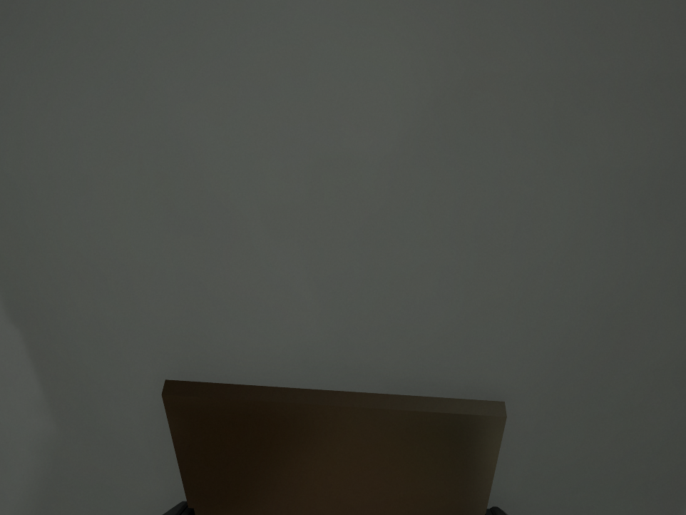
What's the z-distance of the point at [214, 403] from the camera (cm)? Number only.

12.1

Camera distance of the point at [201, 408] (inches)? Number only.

4.8

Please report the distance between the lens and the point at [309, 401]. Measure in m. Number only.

0.121

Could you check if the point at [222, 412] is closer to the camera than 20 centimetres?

yes

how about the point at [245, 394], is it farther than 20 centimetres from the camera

no

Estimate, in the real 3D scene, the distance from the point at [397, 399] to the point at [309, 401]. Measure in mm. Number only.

12

